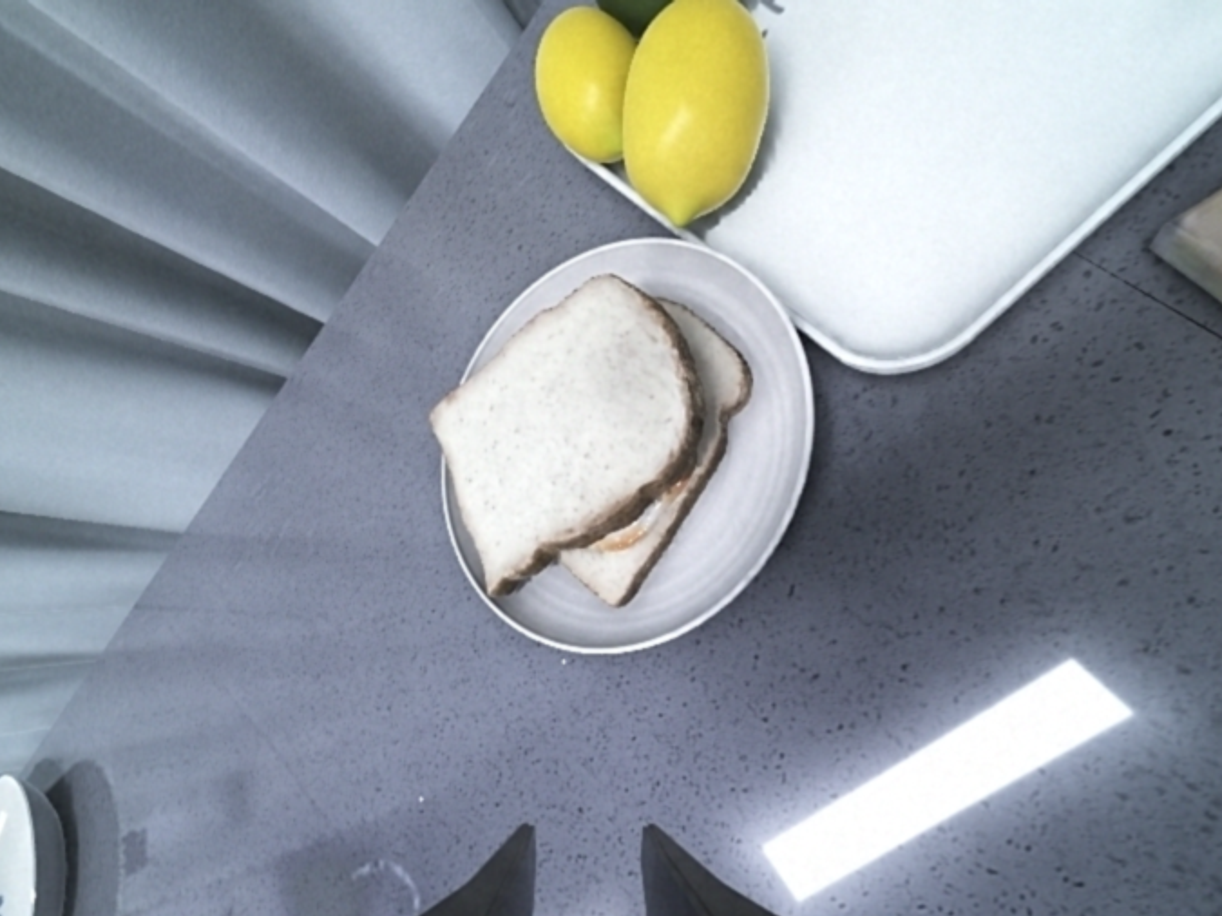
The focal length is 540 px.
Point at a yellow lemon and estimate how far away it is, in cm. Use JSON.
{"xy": [676, 67], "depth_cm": 21.1}
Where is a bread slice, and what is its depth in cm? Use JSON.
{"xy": [545, 404], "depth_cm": 24.5}
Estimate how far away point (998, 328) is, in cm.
19.8
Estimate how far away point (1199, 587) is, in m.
0.16
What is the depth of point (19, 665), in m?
0.58
